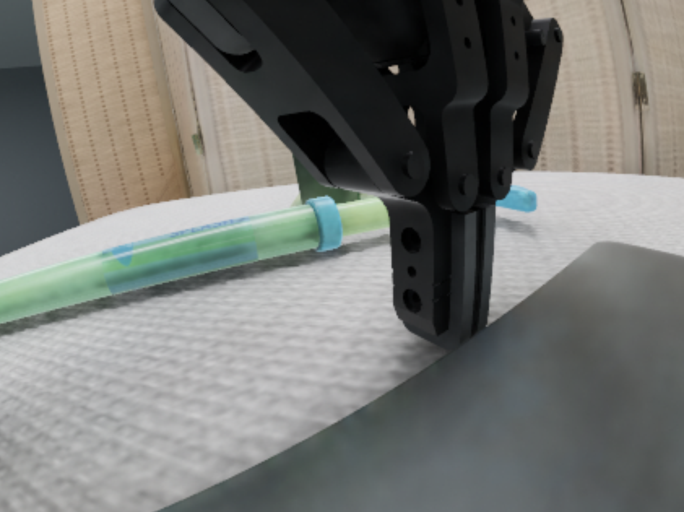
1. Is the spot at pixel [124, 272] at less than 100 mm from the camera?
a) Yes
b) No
b
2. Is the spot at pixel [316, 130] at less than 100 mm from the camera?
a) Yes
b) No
a
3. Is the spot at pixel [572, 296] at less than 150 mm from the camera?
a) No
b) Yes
b
